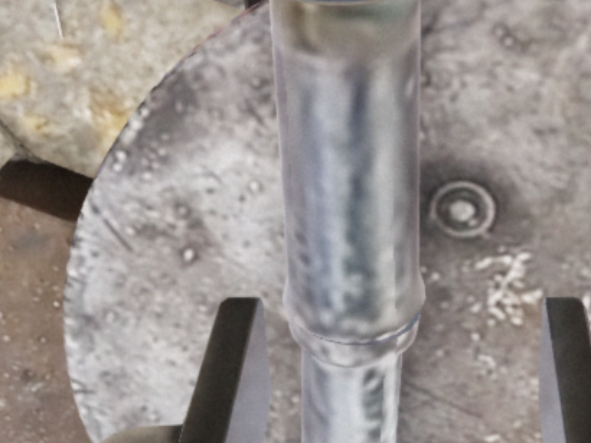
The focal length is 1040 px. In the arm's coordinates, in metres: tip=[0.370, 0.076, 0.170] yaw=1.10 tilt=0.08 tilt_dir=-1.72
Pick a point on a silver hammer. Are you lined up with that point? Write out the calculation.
Silver hammer: at (330, 13)
Where the gripper would land: (439, 121)
Gap right in the image ~ -0.017 m
Gap up in the image ~ 0.036 m
Image right, in the arm's axes = (cos(yaw), sin(yaw)) = (cos(1.10), sin(1.10)) = (0.454, 0.891)
Image up, in the arm's axes = (-sin(yaw), cos(yaw)) = (-0.891, 0.454)
Move = gap right * image right + gap up * image up = -0.017 * (0.454, 0.891) + 0.036 * (-0.891, 0.454) = (-0.040, 0.001) m
Goal = tip + move = (0.370, 0.076) + (-0.040, 0.001) = (0.330, 0.077) m
Distance to move = sqrt((-0.040)**2 + 0.001**2) = 0.040 m
Lined up (within 0.02 m)? 0.040 >= 0.02, so no
